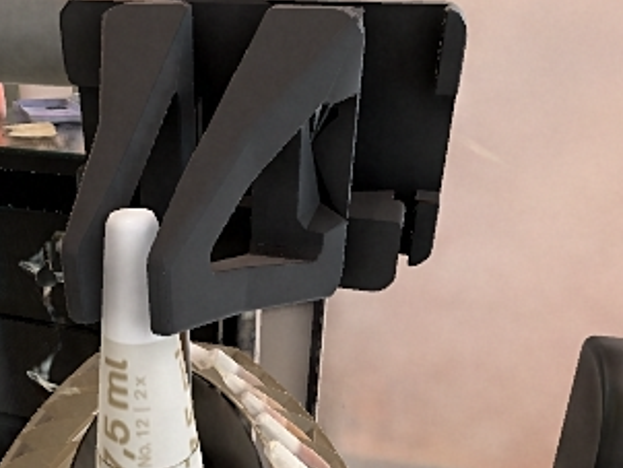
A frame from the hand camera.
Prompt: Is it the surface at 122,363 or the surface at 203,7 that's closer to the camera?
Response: surface at 122,363

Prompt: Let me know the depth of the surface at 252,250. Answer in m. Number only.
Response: 0.166

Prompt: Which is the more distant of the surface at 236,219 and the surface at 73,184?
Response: surface at 73,184

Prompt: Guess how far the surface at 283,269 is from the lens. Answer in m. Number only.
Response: 0.150

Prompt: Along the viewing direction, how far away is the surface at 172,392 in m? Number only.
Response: 0.120

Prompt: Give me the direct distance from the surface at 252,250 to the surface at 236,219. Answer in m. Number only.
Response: 0.019

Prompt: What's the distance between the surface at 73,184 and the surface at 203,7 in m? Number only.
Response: 0.602

